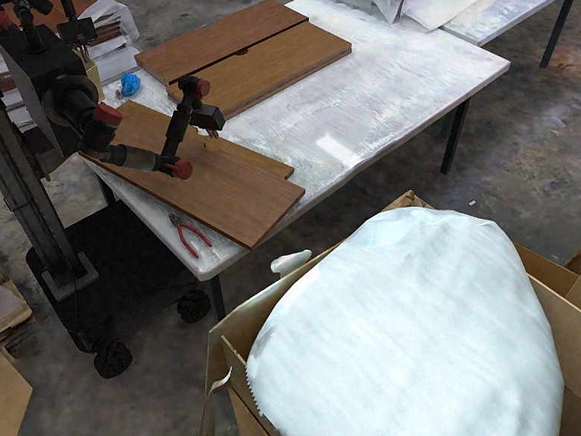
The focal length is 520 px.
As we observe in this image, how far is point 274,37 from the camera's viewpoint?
2.546m

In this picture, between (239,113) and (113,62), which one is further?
(113,62)

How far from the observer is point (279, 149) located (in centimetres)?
205.5

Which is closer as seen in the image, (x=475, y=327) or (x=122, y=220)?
(x=475, y=327)

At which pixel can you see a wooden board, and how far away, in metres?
[247,106], 2.221 metres

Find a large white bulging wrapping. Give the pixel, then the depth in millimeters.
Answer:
[412,295], 1199 millimeters

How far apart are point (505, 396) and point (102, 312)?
5.022 ft

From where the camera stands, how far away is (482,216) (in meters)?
2.783

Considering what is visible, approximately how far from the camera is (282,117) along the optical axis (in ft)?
7.196

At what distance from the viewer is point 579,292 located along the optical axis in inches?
51.46

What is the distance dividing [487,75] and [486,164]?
2.585 ft

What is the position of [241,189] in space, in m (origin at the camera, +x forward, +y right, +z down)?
(1.841, -0.175, -0.104)

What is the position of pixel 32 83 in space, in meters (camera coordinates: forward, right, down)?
(1.421, -0.731, -0.383)

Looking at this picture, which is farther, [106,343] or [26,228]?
[106,343]

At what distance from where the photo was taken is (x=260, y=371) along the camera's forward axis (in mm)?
1130

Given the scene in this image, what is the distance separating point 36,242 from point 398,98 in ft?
5.208

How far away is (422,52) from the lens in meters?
2.521

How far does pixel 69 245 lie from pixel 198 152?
612mm

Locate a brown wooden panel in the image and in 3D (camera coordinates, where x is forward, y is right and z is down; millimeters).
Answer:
[291,62], at (2392, 3, -726)

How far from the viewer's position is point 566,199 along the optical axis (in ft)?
9.387
